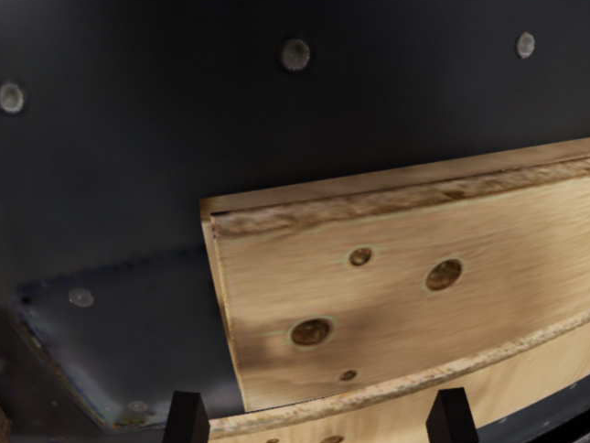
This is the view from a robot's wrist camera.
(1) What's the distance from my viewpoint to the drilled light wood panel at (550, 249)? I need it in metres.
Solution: Roughly 0.158 metres.
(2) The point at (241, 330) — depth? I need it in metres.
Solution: Somewhere near 0.139 metres.
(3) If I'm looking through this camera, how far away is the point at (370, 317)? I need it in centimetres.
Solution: Depth: 15.0 centimetres.
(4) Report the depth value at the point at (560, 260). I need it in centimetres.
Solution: It's about 16.4 centimetres away.
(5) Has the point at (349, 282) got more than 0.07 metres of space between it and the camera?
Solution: yes
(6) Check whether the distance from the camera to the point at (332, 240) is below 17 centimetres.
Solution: yes
